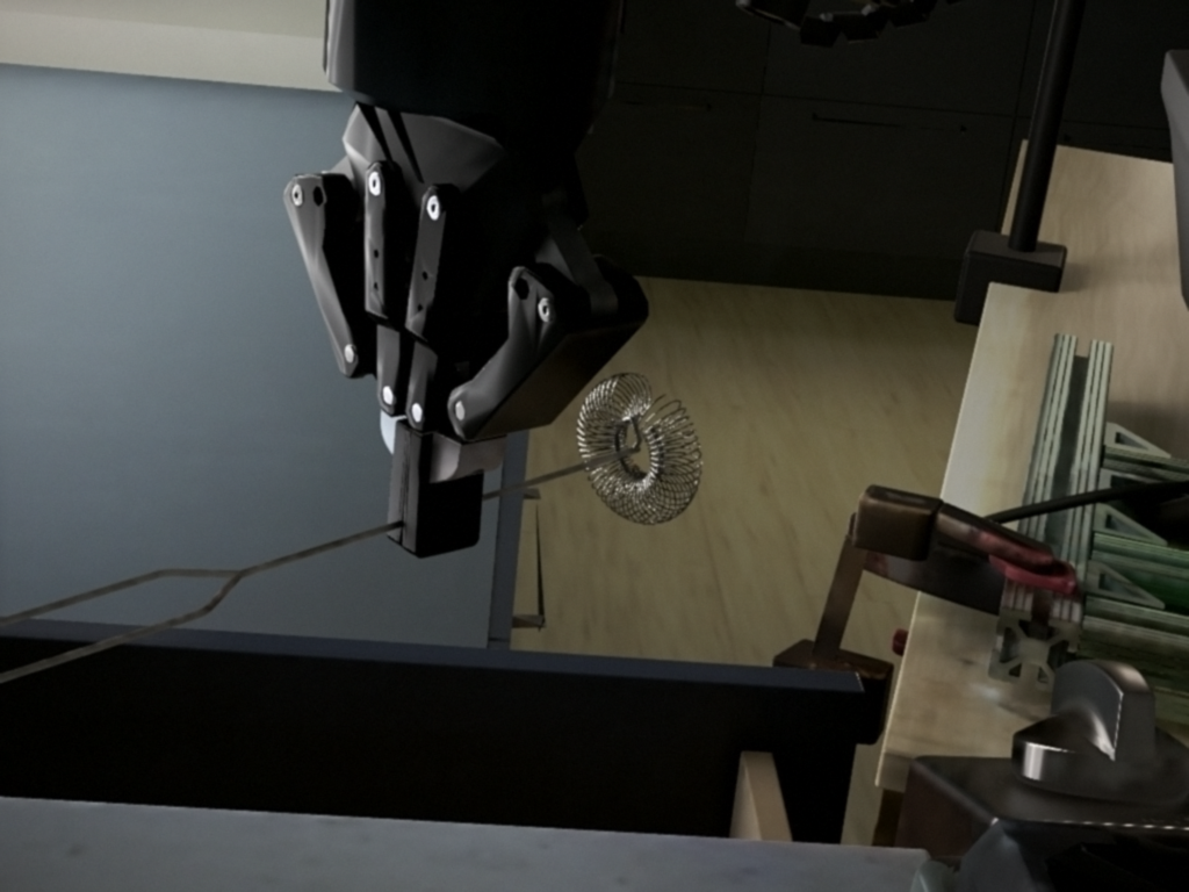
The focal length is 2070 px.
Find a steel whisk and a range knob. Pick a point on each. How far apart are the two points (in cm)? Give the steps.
Steel whisk: pixel (624, 423), depth ≈ 61.0 cm
Range knob: pixel (1096, 738), depth ≈ 57.6 cm
Gap in the image plane ≈ 15.7 cm
Depth gap = 61.0 − 57.6 = 3.4 cm
Distance = √(gap in the image plane² + depth gap²) = √(15.7² + 3.4²) = 16.1 cm
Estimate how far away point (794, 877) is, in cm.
55.8
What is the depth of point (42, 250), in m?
1.617
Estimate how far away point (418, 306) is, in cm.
52.9
